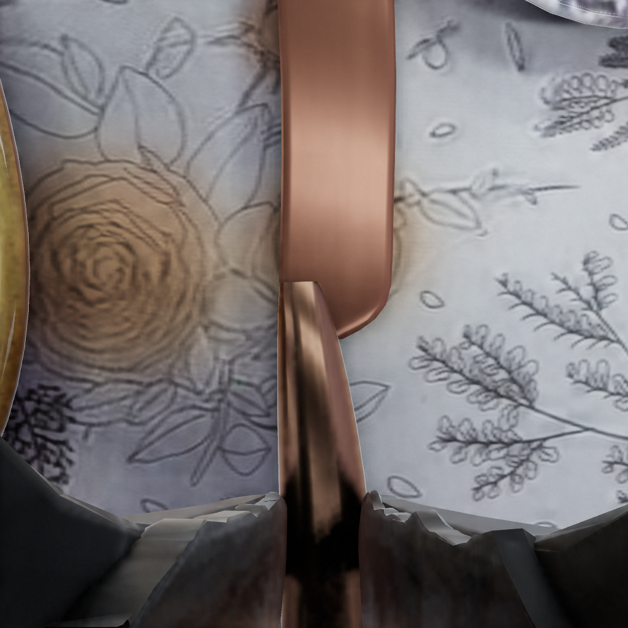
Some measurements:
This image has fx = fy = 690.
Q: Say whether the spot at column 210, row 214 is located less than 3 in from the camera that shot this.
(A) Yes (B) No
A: (B)
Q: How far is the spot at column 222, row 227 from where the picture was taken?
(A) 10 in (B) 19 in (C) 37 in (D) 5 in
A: (D)
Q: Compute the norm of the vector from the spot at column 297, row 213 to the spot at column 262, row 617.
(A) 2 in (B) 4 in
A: (A)
